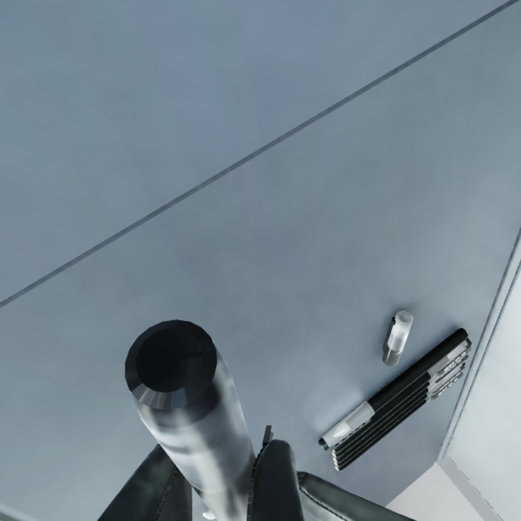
- Tell me whether the black pen at pixel (452, 340) sits left of the fingers. True or false?
= False.
- How far should the end effector advance along its axis to be level with the black pen at pixel (452, 340), in cm?
= 32.9
